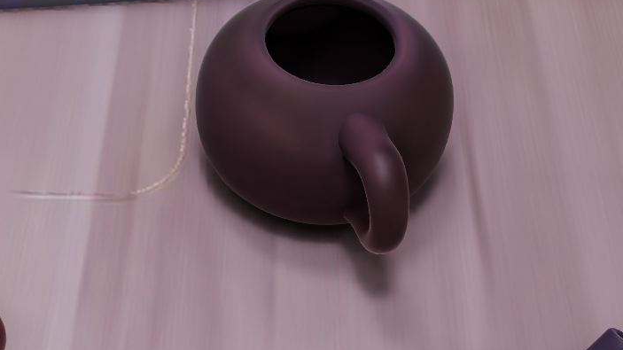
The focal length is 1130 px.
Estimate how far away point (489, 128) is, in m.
0.39
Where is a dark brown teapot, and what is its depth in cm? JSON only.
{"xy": [346, 82], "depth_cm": 39.3}
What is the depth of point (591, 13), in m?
0.42
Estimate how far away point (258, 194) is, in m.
0.34
